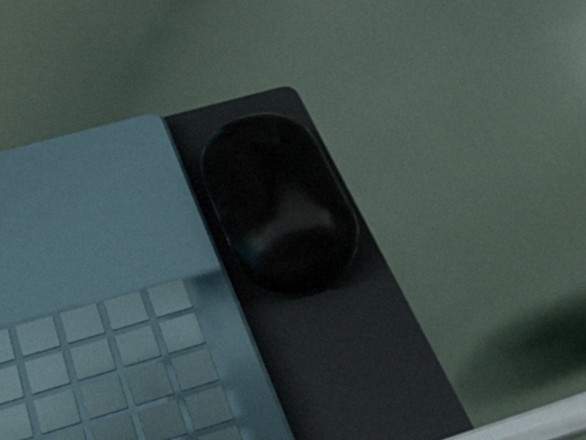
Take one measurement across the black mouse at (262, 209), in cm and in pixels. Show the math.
True size: about 5.4 cm
Edges: (222, 227), (336, 178)
Size in the image = sqrt((336 - 222)^2 + (227 - 178)^2) = 124 px
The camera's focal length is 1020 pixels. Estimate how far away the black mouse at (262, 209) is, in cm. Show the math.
Depth = focal length * true size / size in the image = 1020 * 5.4 / 124 = 44.4 cm
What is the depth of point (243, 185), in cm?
43.7
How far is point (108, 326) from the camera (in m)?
0.420
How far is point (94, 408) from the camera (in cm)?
39.7
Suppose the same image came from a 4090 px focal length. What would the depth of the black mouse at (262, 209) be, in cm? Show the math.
Depth = focal length * true size / size in the image = 4090 * 5.4 / 124 = 178.1 cm
